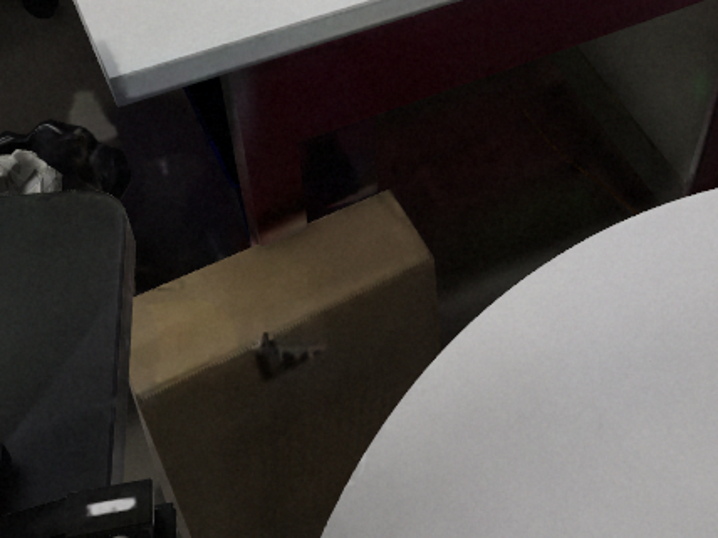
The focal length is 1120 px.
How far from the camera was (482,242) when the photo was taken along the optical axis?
5.758ft

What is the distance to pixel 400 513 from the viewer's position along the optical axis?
0.702 m

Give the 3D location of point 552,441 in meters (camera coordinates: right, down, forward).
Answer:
(0.126, 0.112, 0.724)

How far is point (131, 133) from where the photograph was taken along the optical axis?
191.8 centimetres

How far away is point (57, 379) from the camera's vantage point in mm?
513

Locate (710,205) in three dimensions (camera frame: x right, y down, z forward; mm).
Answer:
(271, -49, 834)

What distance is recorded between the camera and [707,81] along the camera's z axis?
1.528 m

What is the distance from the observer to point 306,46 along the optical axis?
0.986 meters

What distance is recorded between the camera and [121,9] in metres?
0.975

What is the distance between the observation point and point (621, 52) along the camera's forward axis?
173.8 cm

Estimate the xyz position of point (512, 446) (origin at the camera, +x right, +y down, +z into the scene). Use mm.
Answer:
(100, 115, 724)

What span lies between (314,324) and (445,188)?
74.0cm

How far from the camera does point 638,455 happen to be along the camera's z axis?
0.715 meters
